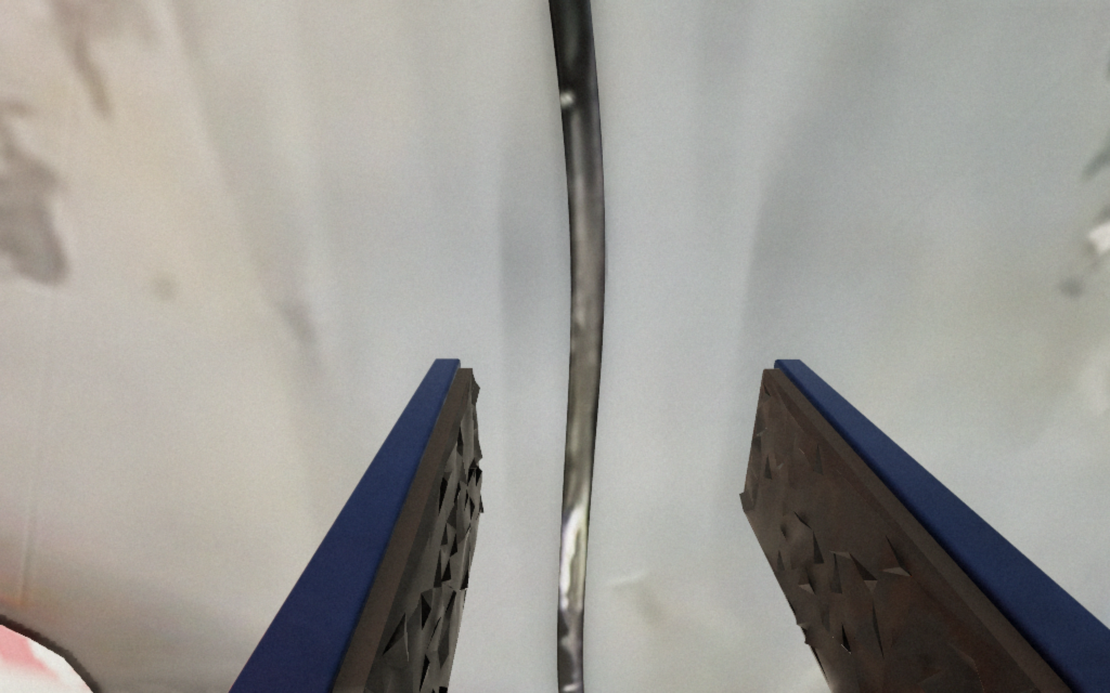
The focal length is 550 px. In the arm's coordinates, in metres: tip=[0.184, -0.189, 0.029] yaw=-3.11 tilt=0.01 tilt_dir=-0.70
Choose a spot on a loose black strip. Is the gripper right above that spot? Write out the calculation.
Loose black strip: at (585, 200)
Spot straight below the gripper: (600, 360)
Error right in the image ≈ -0.004 m
Error up in the image ≈ 0.032 m
Image right, in the arm's axes = (cos(yaw), sin(yaw)) = (cos(-3.11), sin(-3.11)) = (-1.000, -0.032)
Image up, in the arm's axes = (-sin(yaw), cos(yaw)) = (0.032, -1.000)
Move = error right · image right + error up · image up = -0.004 · (-1.000, -0.032) + 0.032 · (0.032, -1.000) = (0.005, -0.032) m
Target = tip + move = (0.184, -0.189) + (0.005, -0.032) = (0.189, -0.221) m
Distance to move = √(0.005² + (-0.032)²) = 0.032 m
Lined up (within 0.02 m)? 0.032 ≥ 0.02, so no
